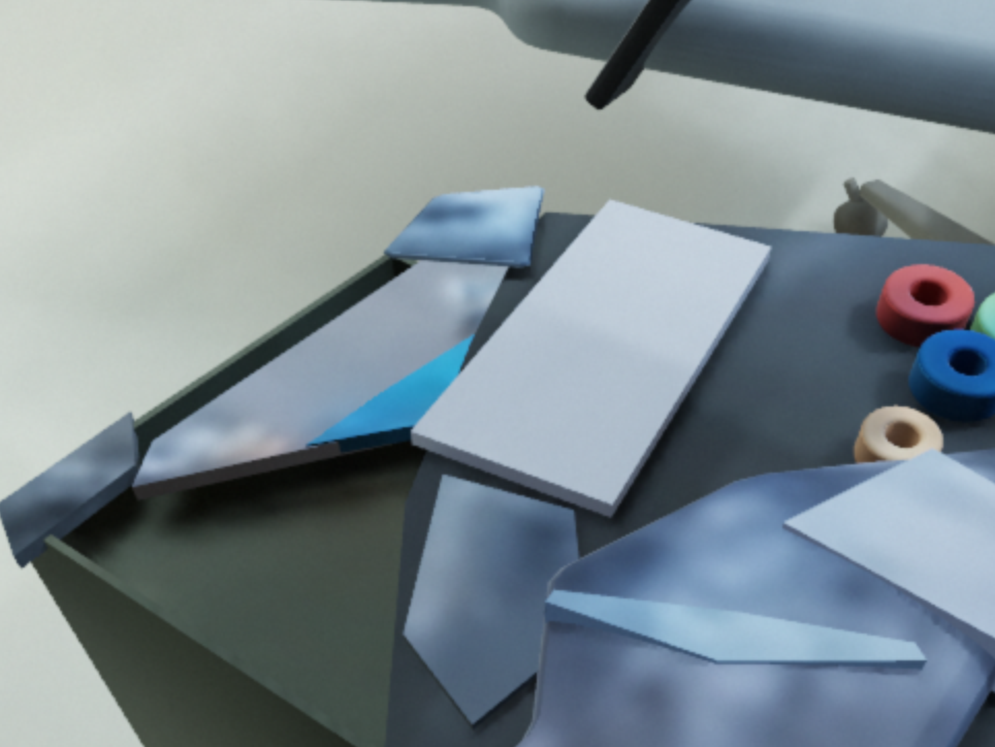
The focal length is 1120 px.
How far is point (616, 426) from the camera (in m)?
0.426
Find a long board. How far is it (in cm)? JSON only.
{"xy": [634, 327], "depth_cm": 45.8}
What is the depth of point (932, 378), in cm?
42.0
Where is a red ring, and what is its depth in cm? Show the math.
Pixel: (934, 294)
Endpoints: (881, 292), (967, 320)
Apparent size = √((967 - 881)² + (320 - 292)²) = 90 px
Actual size ≈ 3.4 cm
Depth = focal length · actual size / apparent size = 1120 · 3.4 / 90 = 42.3 cm
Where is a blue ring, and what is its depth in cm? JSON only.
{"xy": [969, 388], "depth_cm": 41.5}
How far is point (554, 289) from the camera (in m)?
0.474
